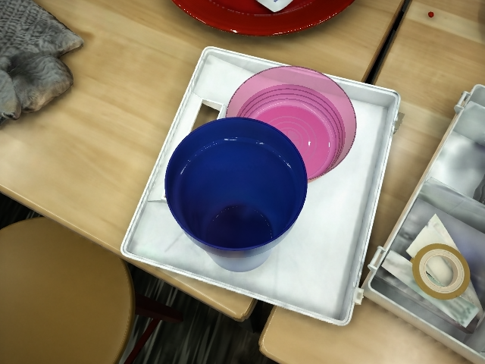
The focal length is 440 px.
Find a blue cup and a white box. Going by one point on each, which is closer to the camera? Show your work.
Blue cup: pixel (260, 171), depth ~ 34.4 cm
White box: pixel (467, 138), depth ~ 44.2 cm
Compare the depths: 34.4 < 44.2
Closer: blue cup
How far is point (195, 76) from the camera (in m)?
0.452
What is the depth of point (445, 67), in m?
0.476
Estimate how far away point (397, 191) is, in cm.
42.8
